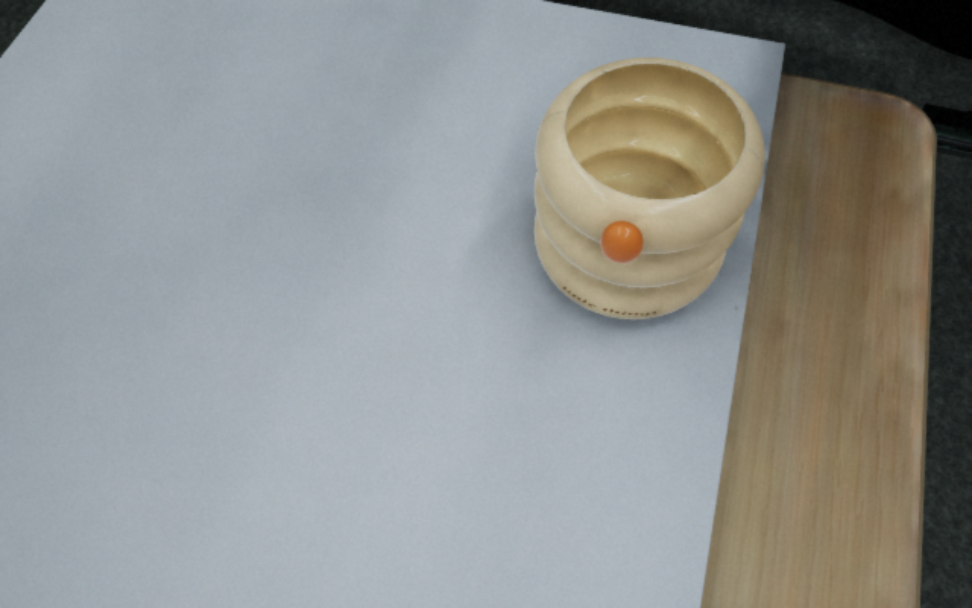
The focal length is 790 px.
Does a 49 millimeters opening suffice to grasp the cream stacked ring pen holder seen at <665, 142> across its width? no
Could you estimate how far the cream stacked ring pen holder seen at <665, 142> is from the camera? 427 millimeters or so.
